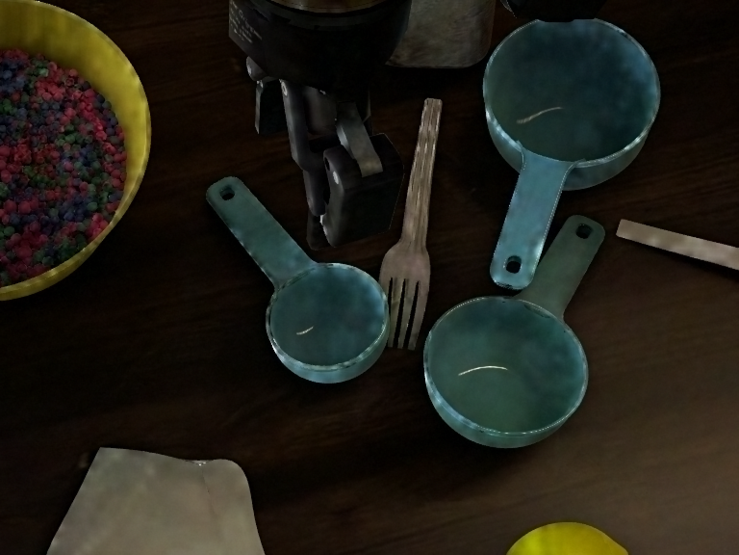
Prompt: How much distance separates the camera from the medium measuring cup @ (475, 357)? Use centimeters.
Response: 88.8

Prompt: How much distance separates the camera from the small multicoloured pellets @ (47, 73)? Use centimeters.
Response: 93.1

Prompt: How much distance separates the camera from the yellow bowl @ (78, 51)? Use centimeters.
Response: 92.2

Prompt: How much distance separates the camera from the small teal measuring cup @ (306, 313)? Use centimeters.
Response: 90.1

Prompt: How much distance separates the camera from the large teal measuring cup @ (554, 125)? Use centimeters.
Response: 95.4

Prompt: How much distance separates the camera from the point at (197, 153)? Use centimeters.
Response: 95.1

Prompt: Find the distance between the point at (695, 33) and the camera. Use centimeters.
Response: 98.4

